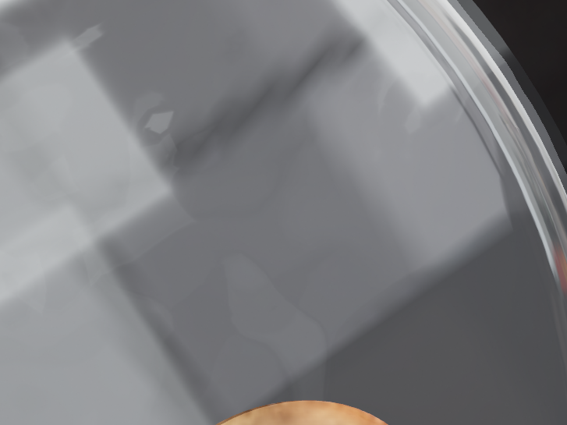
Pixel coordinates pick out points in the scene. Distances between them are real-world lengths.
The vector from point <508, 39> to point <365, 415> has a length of 0.108 m.
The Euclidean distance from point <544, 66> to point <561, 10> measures 0.015 m.
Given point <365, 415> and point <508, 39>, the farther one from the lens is point <508, 39>.
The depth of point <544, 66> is 0.170 m.
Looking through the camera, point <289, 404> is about 0.151 m away.
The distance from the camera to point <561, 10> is 0.164 m.
